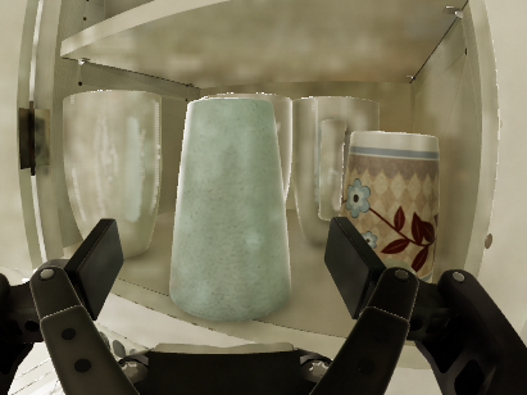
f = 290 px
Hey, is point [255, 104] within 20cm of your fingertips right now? yes
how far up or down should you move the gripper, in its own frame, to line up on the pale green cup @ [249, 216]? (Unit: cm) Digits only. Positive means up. -1.1
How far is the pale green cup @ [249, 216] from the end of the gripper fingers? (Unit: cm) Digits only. 3.6
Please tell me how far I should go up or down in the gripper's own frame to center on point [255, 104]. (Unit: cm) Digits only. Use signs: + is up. 4.8
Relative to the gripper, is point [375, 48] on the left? no
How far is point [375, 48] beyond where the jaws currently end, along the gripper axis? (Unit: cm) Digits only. 14.2
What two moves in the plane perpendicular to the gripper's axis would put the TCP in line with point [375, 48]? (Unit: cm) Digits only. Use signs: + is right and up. (13.9, 10.2)
